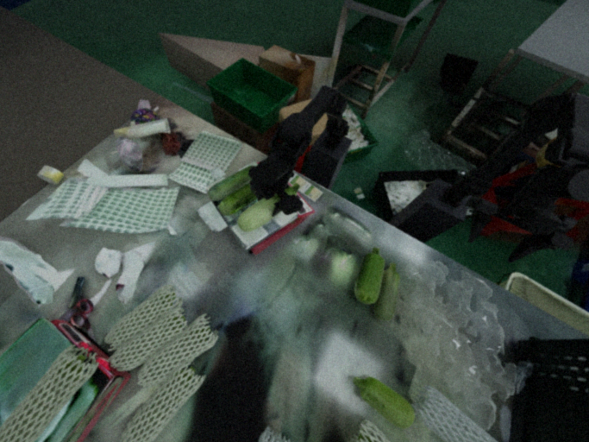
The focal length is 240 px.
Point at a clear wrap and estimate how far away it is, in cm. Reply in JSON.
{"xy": [468, 363], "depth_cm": 69.6}
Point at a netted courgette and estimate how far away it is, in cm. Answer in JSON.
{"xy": [169, 361], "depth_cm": 66.4}
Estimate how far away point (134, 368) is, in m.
0.698
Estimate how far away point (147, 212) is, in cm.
91.7
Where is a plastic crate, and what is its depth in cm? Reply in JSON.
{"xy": [247, 85], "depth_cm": 199.7}
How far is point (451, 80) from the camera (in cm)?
173.7
